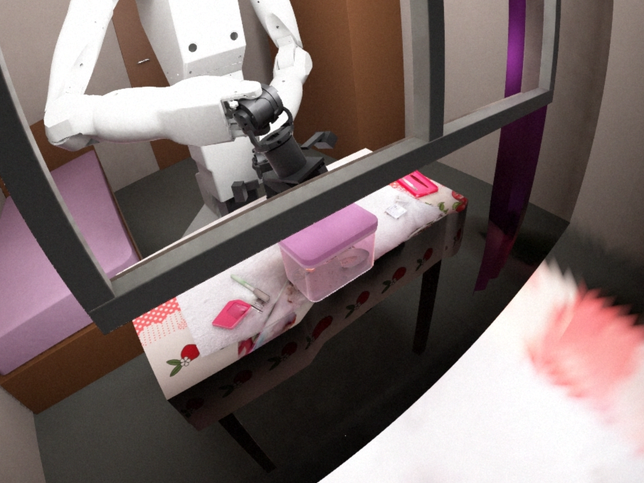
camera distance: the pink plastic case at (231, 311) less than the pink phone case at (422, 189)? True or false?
true
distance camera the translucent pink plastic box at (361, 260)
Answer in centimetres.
Roughly 69.1 cm from the viewpoint.
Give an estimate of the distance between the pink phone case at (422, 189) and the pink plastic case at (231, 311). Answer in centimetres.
59.1 cm
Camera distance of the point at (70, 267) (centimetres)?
Estimated at 26.2 cm.
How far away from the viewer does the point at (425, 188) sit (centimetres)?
I'd estimate 94.2 cm.
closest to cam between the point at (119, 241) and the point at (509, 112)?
The point at (509, 112) is nearer.
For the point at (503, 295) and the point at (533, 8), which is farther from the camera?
It would be the point at (503, 295).
